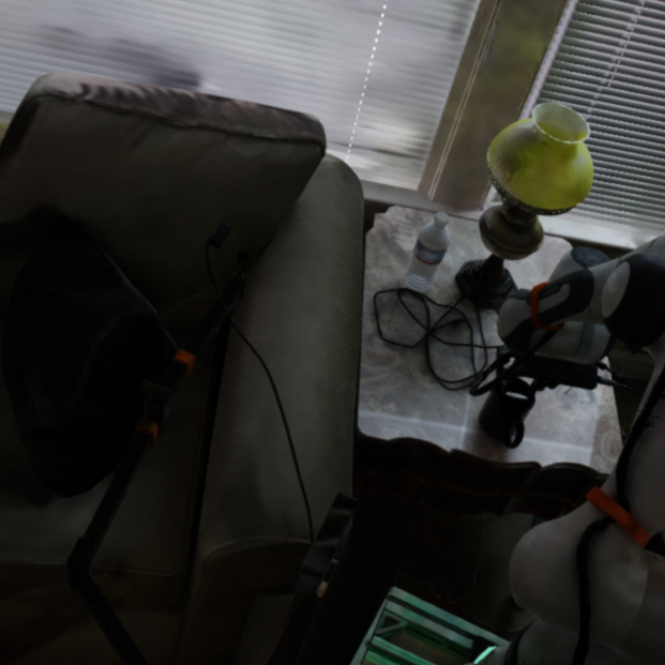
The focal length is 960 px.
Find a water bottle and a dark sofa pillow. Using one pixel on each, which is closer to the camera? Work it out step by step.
Water bottle: at (432, 247), depth ~ 191.1 cm
Dark sofa pillow: at (59, 333), depth ~ 156.4 cm
Depths: 156.4 < 191.1
Answer: dark sofa pillow
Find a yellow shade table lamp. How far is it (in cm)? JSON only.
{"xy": [550, 177], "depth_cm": 173.3}
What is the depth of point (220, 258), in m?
1.766
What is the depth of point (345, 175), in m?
1.986
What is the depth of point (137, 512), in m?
1.627
